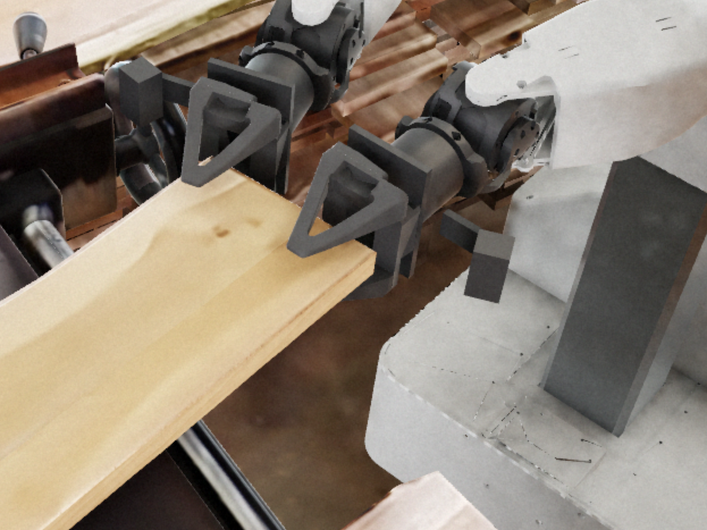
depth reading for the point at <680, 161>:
1.32 m
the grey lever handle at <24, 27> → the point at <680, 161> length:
0.66 m
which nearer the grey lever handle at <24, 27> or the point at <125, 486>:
the point at <125, 486>
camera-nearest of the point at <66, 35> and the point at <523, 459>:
the point at <66, 35>
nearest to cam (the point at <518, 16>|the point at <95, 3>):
the point at <95, 3>
